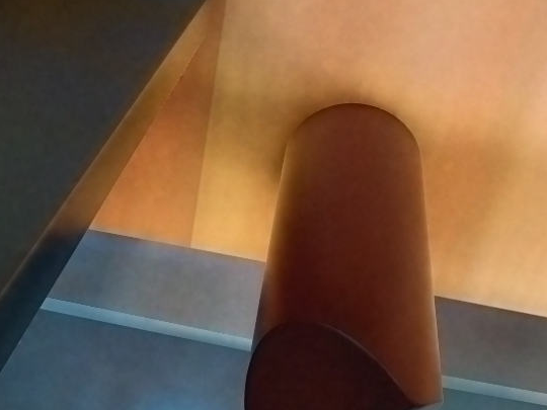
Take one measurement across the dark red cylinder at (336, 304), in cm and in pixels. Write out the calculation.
Real span: about 2.5 cm
Opposite edges: (257, 312), (433, 296)
Apparent span = sqrt((433 - 257)^2 + (312 - 296)^2) = 177 px
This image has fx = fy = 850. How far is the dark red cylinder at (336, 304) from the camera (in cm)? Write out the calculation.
Distance = focal length * real span / apparent span = 850 * 2.5 / 177 = 12.0 cm
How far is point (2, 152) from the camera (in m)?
0.091
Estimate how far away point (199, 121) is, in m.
0.163
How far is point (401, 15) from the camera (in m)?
0.152
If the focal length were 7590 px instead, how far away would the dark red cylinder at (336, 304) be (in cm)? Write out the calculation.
Distance = focal length * real span / apparent span = 7590 * 2.5 / 177 = 107.2 cm
